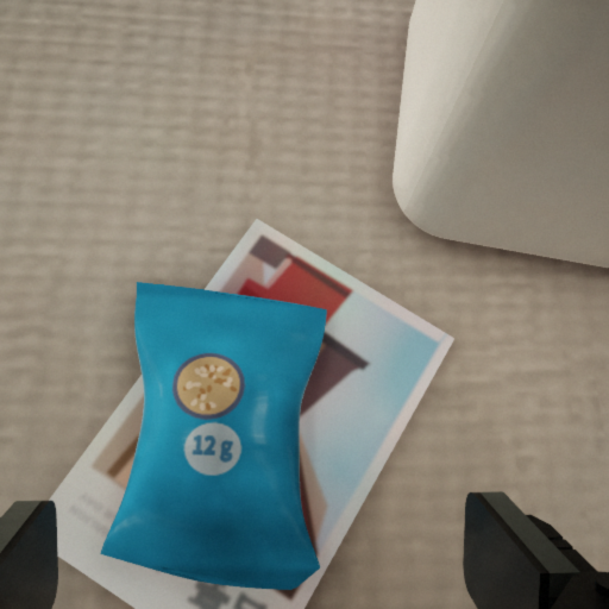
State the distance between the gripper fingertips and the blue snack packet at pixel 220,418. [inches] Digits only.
3.0
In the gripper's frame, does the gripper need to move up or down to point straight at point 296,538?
down
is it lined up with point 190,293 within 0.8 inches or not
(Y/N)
N
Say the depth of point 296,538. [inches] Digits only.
8.7
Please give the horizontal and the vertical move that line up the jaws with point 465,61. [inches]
right: 2.3, then up: 4.5
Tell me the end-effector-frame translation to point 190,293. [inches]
left: 1.0, then up: 1.6, then forward: 4.2
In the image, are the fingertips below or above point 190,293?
below
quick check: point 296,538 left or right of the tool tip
right
